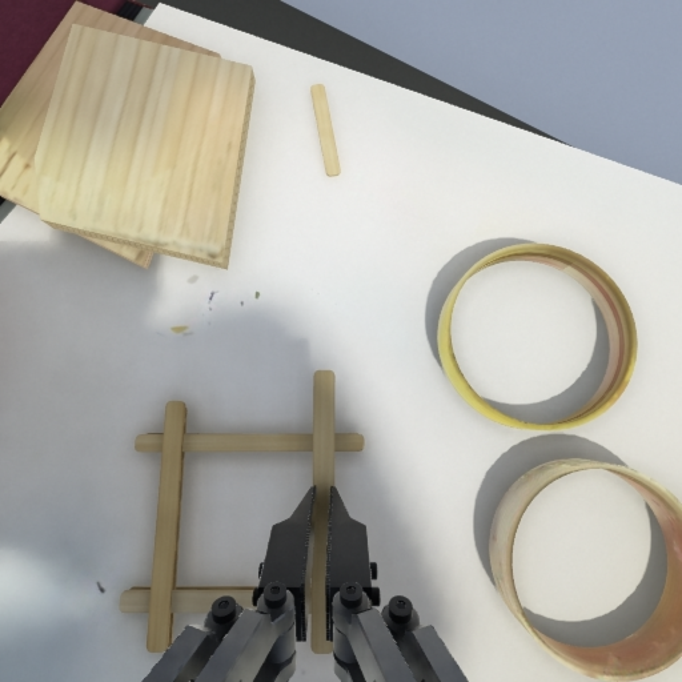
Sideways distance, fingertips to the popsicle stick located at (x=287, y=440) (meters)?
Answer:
0.020 m left.
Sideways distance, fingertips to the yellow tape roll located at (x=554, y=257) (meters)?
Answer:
0.121 m right.
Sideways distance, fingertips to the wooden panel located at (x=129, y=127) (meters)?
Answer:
0.107 m left.
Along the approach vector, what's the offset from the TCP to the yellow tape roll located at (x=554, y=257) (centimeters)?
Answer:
Around 7.0 cm to go.
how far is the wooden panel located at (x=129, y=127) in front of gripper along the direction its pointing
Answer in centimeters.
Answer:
Around 9.3 cm to go.
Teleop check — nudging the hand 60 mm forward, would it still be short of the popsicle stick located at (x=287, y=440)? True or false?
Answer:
false
